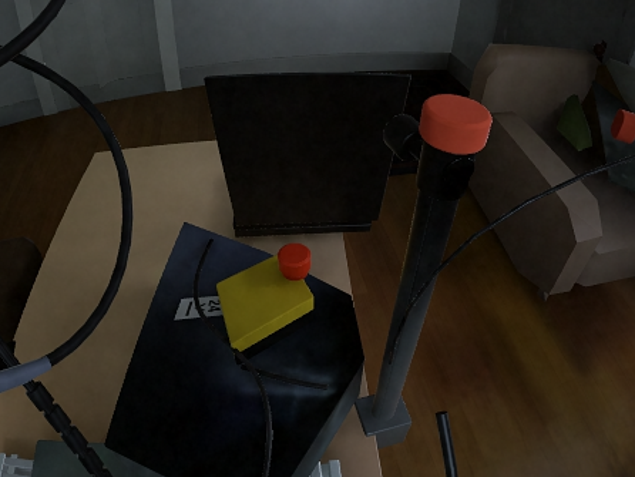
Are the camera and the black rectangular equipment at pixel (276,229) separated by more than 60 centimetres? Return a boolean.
true
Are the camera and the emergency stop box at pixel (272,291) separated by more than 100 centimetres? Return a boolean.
false
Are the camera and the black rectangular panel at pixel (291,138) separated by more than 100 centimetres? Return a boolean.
false
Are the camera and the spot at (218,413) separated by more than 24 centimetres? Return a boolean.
true
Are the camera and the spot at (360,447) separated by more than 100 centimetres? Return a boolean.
false
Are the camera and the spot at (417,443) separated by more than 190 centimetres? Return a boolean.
false
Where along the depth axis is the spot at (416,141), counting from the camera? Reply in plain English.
34.8 centimetres from the camera.
